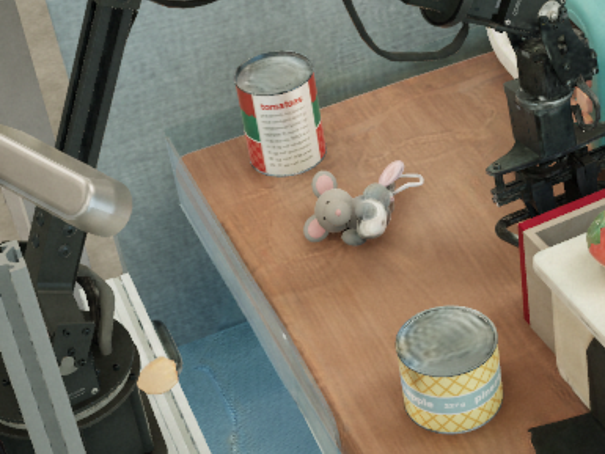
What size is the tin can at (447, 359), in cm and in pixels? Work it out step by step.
True span ≈ 8.3 cm
Endpoints: (443, 306), (454, 433)
Span in pixels = √((454 − 443)² + (433 − 306)²) = 127 px
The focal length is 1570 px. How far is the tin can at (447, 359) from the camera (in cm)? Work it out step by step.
Depth = focal length × true span ÷ span in pixels = 1570 × 8.3 ÷ 127 = 102.6 cm
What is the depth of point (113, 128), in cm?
130.5
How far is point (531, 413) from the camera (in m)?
1.018
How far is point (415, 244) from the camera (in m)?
1.173
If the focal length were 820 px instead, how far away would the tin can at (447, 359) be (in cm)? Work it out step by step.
Depth = focal length × true span ÷ span in pixels = 820 × 8.3 ÷ 127 = 53.6 cm
